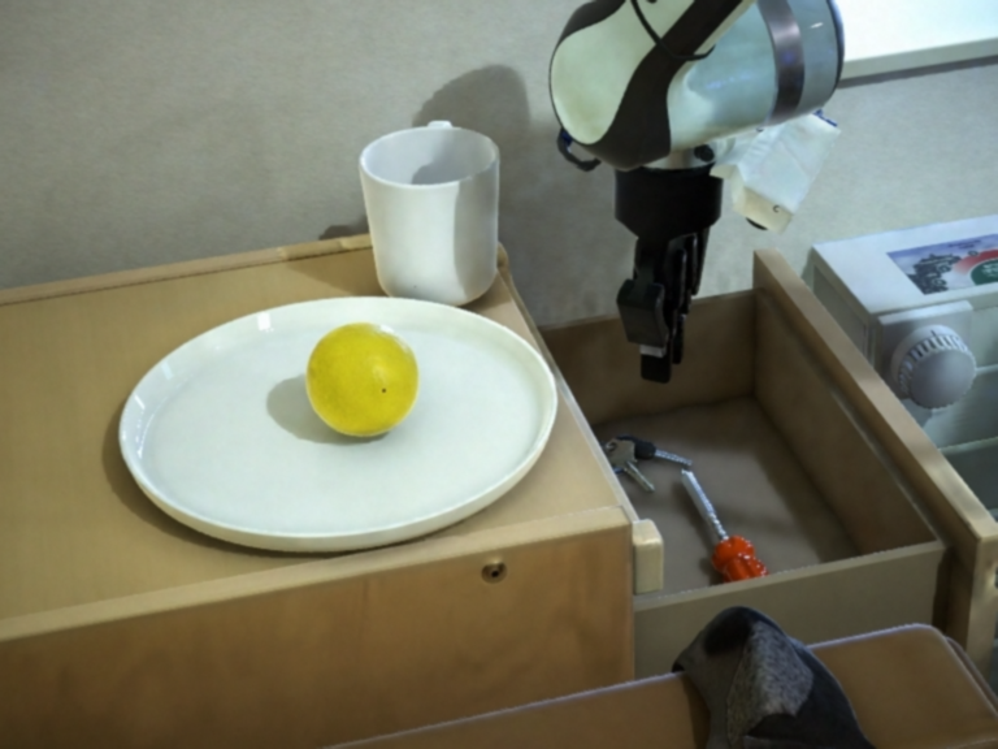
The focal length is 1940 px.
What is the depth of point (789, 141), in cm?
129.5
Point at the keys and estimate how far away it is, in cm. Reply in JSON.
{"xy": [628, 462], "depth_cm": 143.4}
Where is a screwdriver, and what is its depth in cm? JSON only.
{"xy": [741, 562], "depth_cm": 130.1}
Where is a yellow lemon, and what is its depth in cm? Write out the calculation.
Location: (346, 362)
Endpoints: (356, 322), (368, 435)
Size in the image = √((368 - 356)² + (435 - 322)²) = 114 px
Real size ≈ 6.7 cm
Depth = focal length · real size / size in the image = 1940 · 6.7 / 114 = 114.0 cm
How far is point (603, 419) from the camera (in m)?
1.49
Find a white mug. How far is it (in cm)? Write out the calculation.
Location: (426, 224)
Endpoints: (366, 213), (497, 213)
Size in the image = 497 - 366 = 131 px
Real size ≈ 8.7 cm
Depth = focal length · real size / size in the image = 1940 · 8.7 / 131 = 128.8 cm
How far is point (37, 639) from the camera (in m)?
1.03
